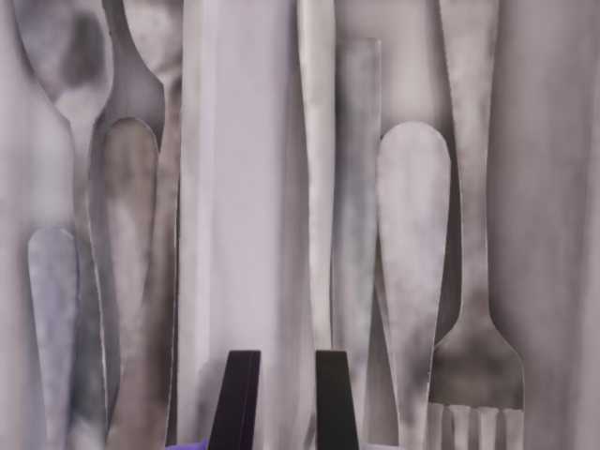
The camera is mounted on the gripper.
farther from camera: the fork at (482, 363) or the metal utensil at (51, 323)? the metal utensil
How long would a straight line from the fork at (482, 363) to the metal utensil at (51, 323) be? roughly 13.1 cm
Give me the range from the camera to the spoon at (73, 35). roughly 15.0 cm
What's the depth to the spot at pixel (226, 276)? roughly 11.3 cm
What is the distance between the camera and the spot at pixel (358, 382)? roughly 13.0 cm
